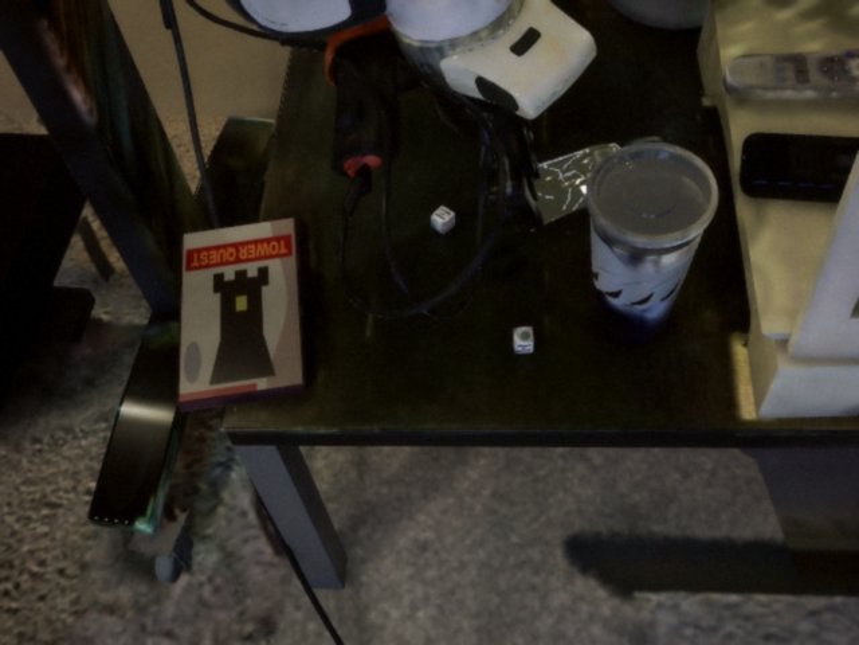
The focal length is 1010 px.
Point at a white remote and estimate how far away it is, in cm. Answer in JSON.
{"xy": [836, 70], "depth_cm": 81.7}
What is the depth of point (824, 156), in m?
0.774
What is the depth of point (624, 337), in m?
0.807
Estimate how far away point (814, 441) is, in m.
0.783
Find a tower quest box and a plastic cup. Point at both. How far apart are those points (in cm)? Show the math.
Tower quest box: at (262, 286), depth: about 87.1 cm
Plastic cup: at (647, 208), depth: about 70.0 cm
Offset across the image: about 30.0 cm
Depth offset = 87.1 - 70.0 = 17.1 cm
Straight-line distance = sqrt(offset across the image^2 + depth offset^2) = sqrt(30.0^2 + 17.1^2) = 34.5 cm
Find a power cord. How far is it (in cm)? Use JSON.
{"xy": [169, 12], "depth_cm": 93.6}
